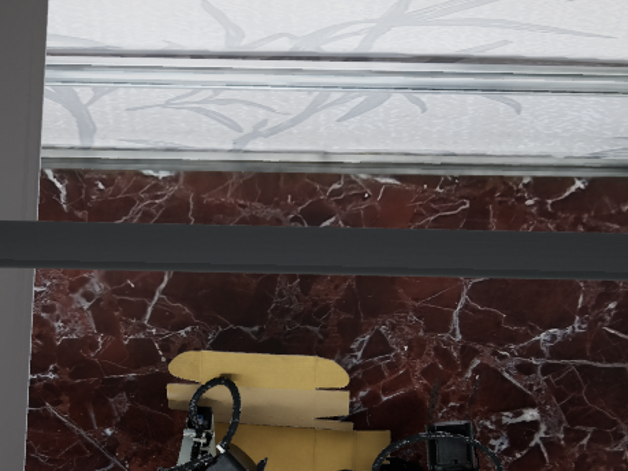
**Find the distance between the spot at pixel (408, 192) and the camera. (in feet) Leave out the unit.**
15.3

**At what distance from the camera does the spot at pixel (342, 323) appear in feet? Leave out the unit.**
15.2

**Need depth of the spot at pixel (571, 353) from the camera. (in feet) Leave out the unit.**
15.1

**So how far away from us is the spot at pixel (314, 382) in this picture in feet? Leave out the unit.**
14.4

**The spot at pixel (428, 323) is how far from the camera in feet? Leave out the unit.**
15.2

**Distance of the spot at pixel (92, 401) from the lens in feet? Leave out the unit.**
15.1

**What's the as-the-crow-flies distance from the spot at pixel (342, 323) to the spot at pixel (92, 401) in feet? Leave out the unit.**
1.1

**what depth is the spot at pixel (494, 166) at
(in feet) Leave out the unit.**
15.5

